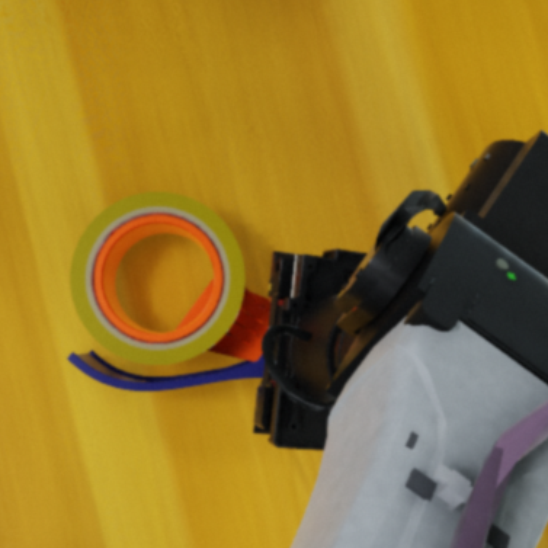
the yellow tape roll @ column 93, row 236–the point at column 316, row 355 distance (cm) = 16.5
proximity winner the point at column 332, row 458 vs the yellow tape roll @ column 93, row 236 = point at column 332, row 458
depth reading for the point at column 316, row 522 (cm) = 20.7
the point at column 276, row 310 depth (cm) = 43.0
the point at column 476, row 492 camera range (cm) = 18.4
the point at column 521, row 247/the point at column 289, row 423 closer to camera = point at column 521, row 247
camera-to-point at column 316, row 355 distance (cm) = 38.6
